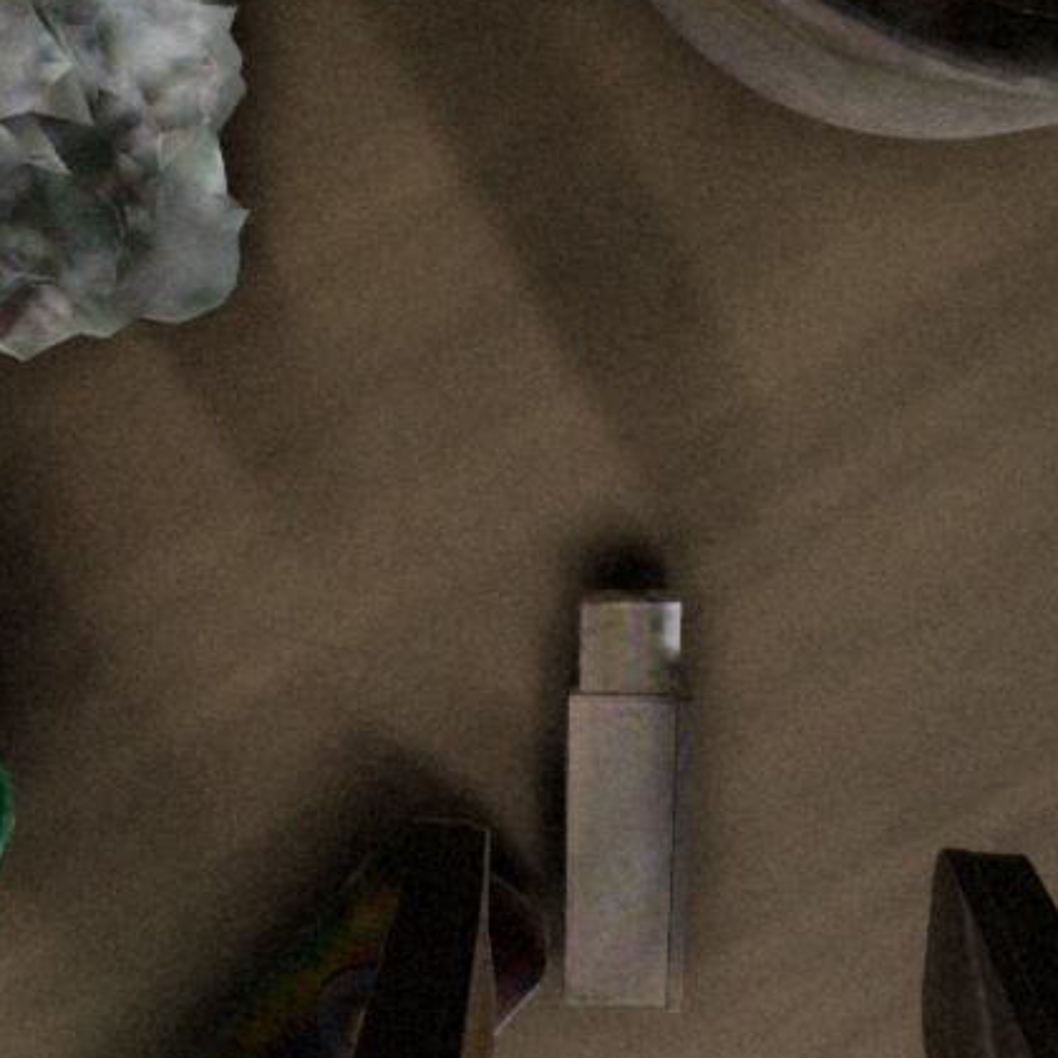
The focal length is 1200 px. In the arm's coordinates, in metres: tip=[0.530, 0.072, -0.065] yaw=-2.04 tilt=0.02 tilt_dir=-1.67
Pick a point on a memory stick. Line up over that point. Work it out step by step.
Memory stick: at (615, 837)
Going straight down, the gripper lands at: (678, 766)
Gap right in the picture: about -0.007 m
Gap up in the picture: about -0.010 m
Picture right, in the arm's axes = (cos(yaw), sin(yaw)) = (cos(-2.04), sin(-2.04)) = (-0.452, -0.892)
Picture up, in the arm's axes = (-sin(yaw), cos(yaw)) = (0.892, -0.452)
Move = gap right * picture right + gap up * picture up = -0.007 * (-0.452, -0.892) + (-0.010) * (0.892, -0.452) = (-0.006, 0.011) m
Target = tip + move = (0.530, 0.072) + (-0.006, 0.011) = (0.524, 0.083) m
Length of the move = sqrt((-0.006)^2 + 0.011^2) = 0.013 m
Lined up before the move (within 0.02 m)? 0.013 < 0.02, so yes
